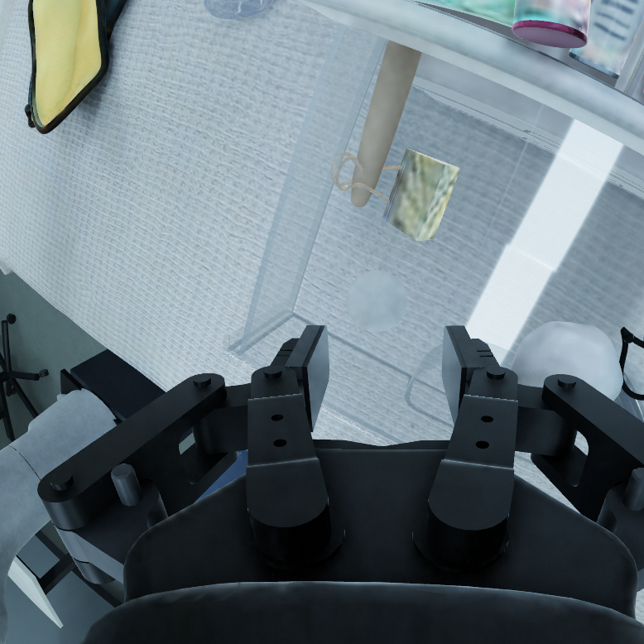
I need to move sideways to line up with pixel (289, 99), and the move is 7.6cm to the left.
Relative to where the gripper currently aims, the tapered peg lies 0.2cm to the right and 8.8cm up.
Measured sideways from the fingers, the position of pixel (174, 161) is 19.3cm to the left.
